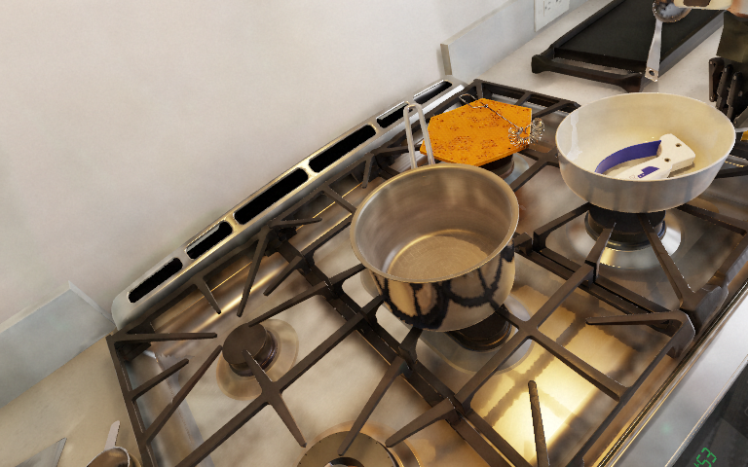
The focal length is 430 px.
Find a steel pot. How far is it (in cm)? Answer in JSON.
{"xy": [413, 224], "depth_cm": 54.5}
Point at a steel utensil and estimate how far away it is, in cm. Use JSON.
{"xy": [660, 7], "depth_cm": 82.8}
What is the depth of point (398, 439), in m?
0.395
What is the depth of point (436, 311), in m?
0.419
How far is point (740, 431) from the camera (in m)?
0.356
